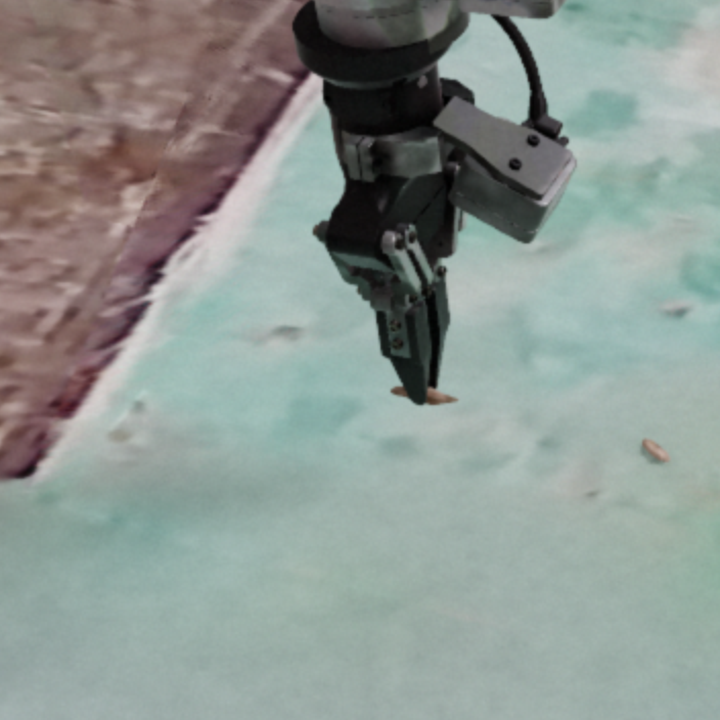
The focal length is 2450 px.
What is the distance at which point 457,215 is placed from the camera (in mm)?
1098

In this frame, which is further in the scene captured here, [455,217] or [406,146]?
[455,217]

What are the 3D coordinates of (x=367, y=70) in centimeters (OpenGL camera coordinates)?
(0.3, 11.9, -100.6)

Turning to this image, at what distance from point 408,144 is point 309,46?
5.8 centimetres

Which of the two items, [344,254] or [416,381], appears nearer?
[344,254]

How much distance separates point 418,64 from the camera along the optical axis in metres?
1.010

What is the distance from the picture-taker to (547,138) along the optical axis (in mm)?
1049

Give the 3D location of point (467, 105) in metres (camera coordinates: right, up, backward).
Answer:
(0.046, 0.109, -1.048)

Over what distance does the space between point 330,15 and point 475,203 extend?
3.99 inches

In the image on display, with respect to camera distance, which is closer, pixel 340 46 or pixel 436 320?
pixel 340 46

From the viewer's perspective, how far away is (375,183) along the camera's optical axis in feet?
3.440

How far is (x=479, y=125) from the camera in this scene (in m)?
1.042

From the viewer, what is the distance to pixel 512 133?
3.426ft

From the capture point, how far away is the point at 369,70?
1.006 metres

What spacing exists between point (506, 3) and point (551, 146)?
9.3 centimetres

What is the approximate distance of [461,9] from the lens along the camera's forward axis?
3.227 ft

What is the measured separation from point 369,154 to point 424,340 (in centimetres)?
11.3

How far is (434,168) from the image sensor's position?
3.407ft

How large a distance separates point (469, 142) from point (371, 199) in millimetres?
49

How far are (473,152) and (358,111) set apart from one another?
51 millimetres

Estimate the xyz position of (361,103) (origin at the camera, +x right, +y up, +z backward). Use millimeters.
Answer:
(0, 107, -1026)
